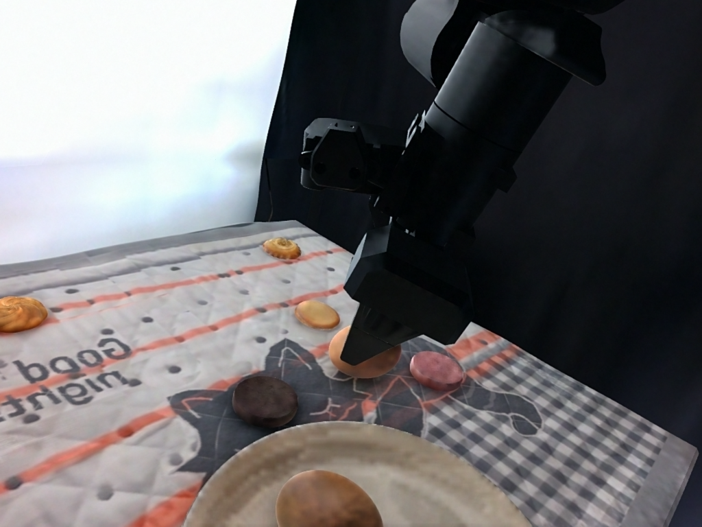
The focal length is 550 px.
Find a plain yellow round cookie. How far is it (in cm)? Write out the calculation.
Location: (315, 312)
Opposite edges: (295, 307), (339, 322)
Size in the image = √((339 − 295)² + (322 − 307)²) = 46 px
Real size ≈ 4.2 cm
Depth = focal length × real size ÷ size in the image = 550 × 4.2 ÷ 46 = 50.2 cm
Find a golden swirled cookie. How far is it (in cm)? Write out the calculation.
Location: (273, 248)
Opposite edges: (263, 248), (300, 248)
Size in the image = 300 − 263 = 37 px
Real size ≈ 4.2 cm
Depth = focal length × real size ÷ size in the image = 550 × 4.2 ÷ 37 = 62.4 cm
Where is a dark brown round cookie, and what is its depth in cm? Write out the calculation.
Location: (256, 407)
Opposite edges: (232, 401), (298, 401)
Size in the image = 298 − 232 = 66 px
Real size ≈ 4.5 cm
Depth = focal length × real size ÷ size in the image = 550 × 4.5 ÷ 66 = 37.5 cm
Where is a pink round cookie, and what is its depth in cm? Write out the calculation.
Location: (439, 364)
Opposite edges: (410, 362), (462, 380)
Size in the image = √((462 − 410)² + (380 − 362)²) = 55 px
Real size ≈ 4.5 cm
Depth = focal length × real size ÷ size in the image = 550 × 4.5 ÷ 55 = 45.0 cm
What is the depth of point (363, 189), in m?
0.307
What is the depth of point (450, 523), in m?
0.324
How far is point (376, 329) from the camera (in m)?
0.315
